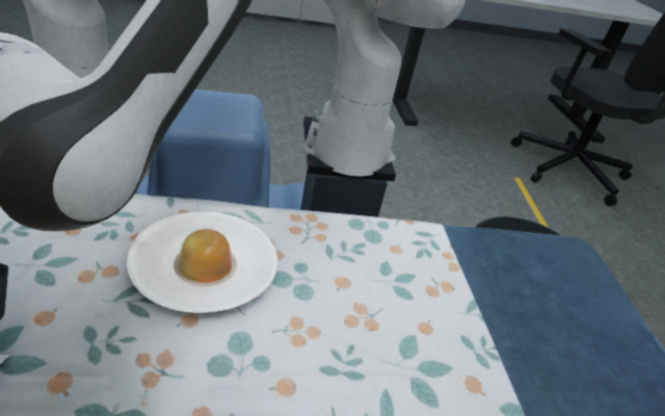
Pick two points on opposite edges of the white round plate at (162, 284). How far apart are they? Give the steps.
Physical span ≈ 20.2 cm
Edge pixels: (126, 262), (277, 262)
Apparent span = 277 - 126 = 151 px
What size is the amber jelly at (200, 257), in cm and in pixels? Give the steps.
Physical span ≈ 8.2 cm
Edge pixels: (175, 257), (234, 257)
Apparent span = 234 - 175 = 59 px
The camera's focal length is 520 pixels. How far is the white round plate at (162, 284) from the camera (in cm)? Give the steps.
Depth = focal length × physical span / apparent span = 520 × 20.2 / 151 = 69.6 cm
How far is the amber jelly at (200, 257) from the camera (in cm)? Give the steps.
Depth = focal length × physical span / apparent span = 520 × 8.2 / 59 = 72.3 cm
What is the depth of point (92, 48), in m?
0.831
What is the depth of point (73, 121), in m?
0.316
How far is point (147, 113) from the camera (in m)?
0.352
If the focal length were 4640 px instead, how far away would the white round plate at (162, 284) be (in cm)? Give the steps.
Depth = focal length × physical span / apparent span = 4640 × 20.2 / 151 = 620.7 cm
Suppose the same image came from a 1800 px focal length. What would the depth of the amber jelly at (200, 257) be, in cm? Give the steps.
Depth = focal length × physical span / apparent span = 1800 × 8.2 / 59 = 250.2 cm
